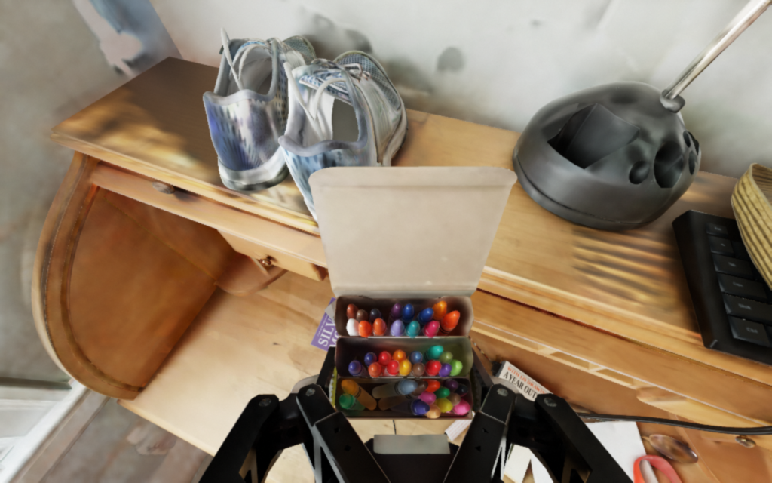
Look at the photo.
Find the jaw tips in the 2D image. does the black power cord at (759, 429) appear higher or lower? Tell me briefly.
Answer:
In the 2D image, the black power cord at (759, 429) appears lower than the jaw tips.
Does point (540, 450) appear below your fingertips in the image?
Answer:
Yes.
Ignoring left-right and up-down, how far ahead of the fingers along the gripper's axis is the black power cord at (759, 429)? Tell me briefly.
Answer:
About 29 millimetres.
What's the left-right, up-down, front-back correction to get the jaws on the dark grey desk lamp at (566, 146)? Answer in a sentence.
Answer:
You'd move 188 millimetres to the right, 151 millimetres up and 149 millimetres forward.
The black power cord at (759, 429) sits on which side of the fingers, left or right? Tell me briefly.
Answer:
Right, that's it.
